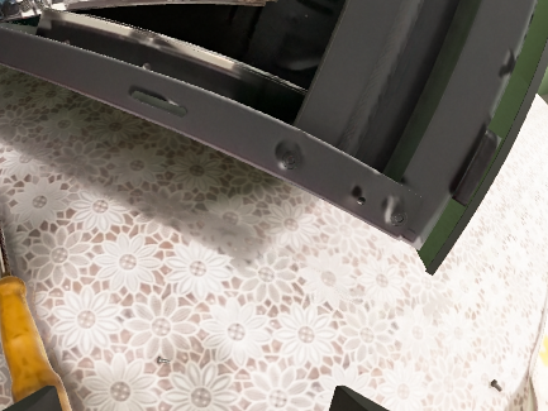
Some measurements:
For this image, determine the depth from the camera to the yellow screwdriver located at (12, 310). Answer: 12.8 centimeters
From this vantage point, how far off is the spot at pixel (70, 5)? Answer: 15.1 centimeters
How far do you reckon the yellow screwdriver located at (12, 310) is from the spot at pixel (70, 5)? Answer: 15.8 centimeters
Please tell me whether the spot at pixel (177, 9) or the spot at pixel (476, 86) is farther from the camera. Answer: the spot at pixel (177, 9)
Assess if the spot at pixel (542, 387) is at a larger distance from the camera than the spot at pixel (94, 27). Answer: yes
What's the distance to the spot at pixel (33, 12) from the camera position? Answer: 14.7 centimeters
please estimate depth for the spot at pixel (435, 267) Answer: 10.2 centimeters
